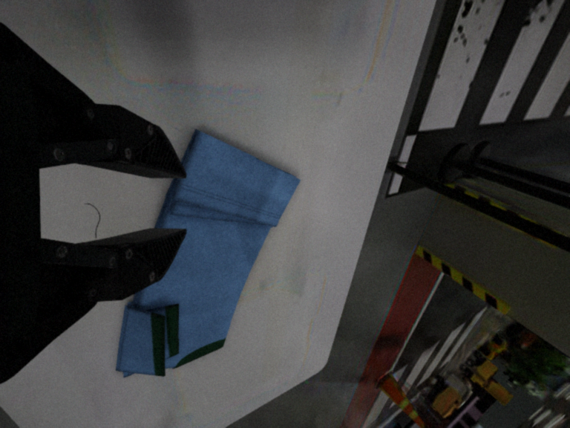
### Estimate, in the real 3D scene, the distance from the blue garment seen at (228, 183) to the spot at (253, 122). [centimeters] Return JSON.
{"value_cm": 7.7}

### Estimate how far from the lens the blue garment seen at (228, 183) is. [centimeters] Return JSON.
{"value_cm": 32.0}

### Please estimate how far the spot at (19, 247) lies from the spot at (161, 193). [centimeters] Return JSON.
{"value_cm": 25.6}

